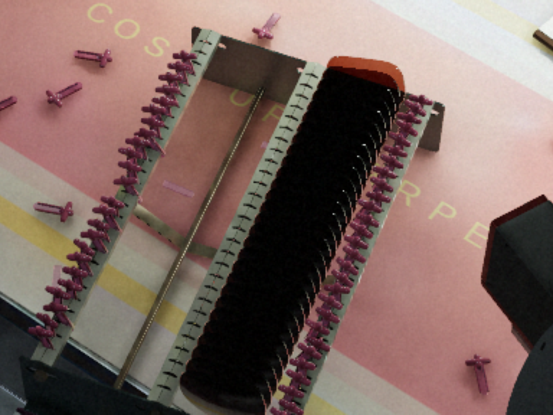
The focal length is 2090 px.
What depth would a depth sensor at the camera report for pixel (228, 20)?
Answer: 1.64 meters
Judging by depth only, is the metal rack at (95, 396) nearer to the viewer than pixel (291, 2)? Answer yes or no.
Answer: Yes
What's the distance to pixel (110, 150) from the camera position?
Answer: 1.57 meters
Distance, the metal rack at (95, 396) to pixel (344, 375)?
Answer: 0.18 meters
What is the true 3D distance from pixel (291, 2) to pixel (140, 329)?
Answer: 0.32 meters
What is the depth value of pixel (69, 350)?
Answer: 1.48 meters
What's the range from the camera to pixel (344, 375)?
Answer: 1.46 meters
